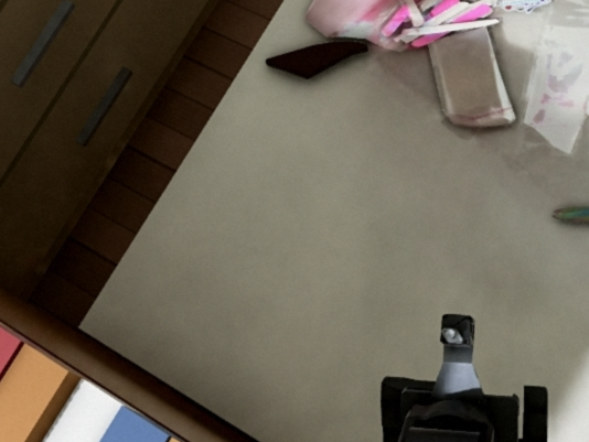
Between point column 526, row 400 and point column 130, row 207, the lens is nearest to point column 526, row 400.
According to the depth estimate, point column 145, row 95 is two hundred twenty-nine centimetres from the camera.
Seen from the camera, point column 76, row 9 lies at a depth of one hundred ninety-nine centimetres.
